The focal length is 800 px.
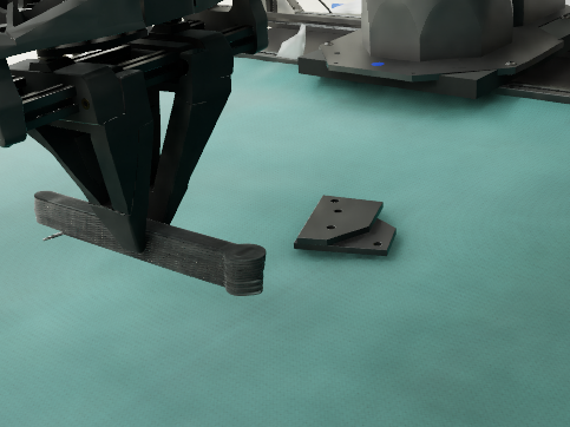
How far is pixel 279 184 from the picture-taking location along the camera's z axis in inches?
21.91

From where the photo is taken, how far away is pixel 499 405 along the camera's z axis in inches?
12.93

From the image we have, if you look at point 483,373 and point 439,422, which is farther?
point 483,373

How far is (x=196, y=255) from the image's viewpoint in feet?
1.125

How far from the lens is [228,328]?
39.4 cm

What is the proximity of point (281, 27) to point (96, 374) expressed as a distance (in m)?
0.741

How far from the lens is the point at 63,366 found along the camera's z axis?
374 millimetres

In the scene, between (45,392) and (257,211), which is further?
(257,211)

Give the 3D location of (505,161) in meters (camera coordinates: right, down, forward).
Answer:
(0.151, -0.036, 0.562)

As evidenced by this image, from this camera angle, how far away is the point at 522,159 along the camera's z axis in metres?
0.561

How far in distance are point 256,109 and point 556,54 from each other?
0.271 m

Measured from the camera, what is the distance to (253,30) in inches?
14.52

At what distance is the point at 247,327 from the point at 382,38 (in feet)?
1.264

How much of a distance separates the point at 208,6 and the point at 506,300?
202mm

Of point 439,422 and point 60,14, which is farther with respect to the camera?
point 439,422

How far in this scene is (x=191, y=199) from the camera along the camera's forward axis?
1.778ft

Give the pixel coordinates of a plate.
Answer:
[354, 215]

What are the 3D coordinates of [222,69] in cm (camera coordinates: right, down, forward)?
(-2.7, -6.2, 34.2)
